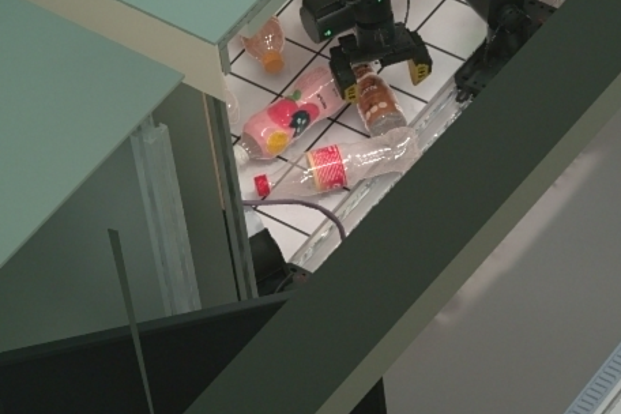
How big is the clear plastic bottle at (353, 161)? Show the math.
True size ≈ 22.2 cm
Opposite edges: (265, 184), (416, 145)
Apparent size = sqrt((416 - 265)^2 + (184 - 145)^2) = 156 px
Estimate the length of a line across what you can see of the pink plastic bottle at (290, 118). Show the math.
True size ≈ 6.0 cm
Opposite edges: (276, 100), (302, 133)
Apparent size = sqrt((302 - 276)^2 + (133 - 100)^2) = 42 px
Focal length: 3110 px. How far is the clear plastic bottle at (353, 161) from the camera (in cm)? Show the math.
Distance = focal length * true size / apparent size = 3110 * 22.2 / 156 = 442.6 cm
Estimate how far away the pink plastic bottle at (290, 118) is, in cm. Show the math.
Distance = focal length * true size / apparent size = 3110 * 6.0 / 42 = 444.3 cm
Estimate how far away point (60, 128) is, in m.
3.191
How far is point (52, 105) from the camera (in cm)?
321.3
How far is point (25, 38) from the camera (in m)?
3.280
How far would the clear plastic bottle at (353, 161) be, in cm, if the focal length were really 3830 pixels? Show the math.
Distance = focal length * true size / apparent size = 3830 * 22.2 / 156 = 545.0 cm
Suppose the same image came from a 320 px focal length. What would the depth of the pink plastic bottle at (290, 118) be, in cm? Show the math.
Distance = focal length * true size / apparent size = 320 * 6.0 / 42 = 45.7 cm
